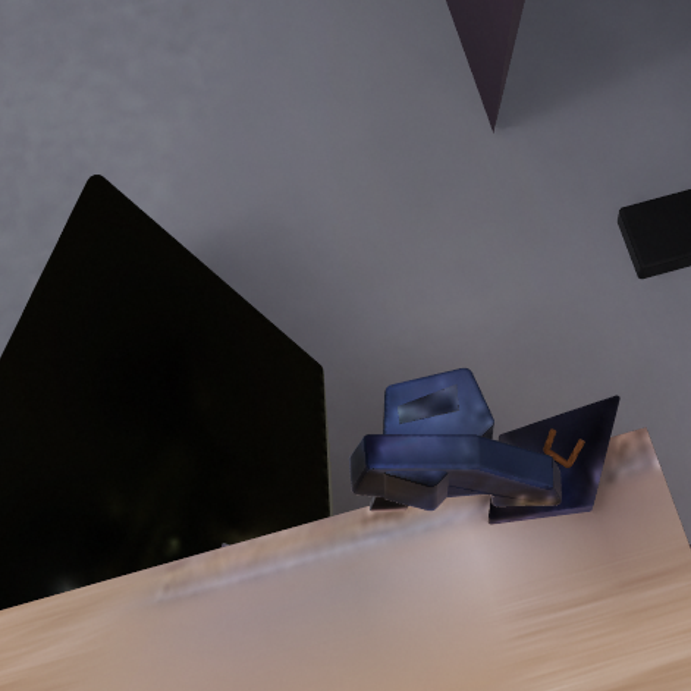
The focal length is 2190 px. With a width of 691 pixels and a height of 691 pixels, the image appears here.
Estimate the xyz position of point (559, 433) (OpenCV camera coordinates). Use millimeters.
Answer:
(102, 42, 1039)

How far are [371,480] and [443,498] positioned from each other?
0.038 meters

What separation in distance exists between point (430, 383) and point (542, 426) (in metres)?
0.081

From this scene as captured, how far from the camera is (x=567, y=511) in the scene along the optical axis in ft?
3.369

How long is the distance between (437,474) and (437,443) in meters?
0.014

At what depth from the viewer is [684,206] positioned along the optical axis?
1.853 m

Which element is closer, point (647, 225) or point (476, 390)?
point (476, 390)

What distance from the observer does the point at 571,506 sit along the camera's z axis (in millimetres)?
1024

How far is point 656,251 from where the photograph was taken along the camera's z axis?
1.836 m

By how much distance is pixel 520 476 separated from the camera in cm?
98.1

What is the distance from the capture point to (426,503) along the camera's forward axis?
0.990m

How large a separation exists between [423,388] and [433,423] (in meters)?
0.018

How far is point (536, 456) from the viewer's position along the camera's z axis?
99.1cm

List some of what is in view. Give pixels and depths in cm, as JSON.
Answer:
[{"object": "blue clamp", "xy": [533, 464], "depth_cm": 98.8}]

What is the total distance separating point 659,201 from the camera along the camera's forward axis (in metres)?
1.855

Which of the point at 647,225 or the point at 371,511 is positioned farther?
the point at 647,225

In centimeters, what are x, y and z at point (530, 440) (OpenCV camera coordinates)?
(8.8, 4.5, 103.8)
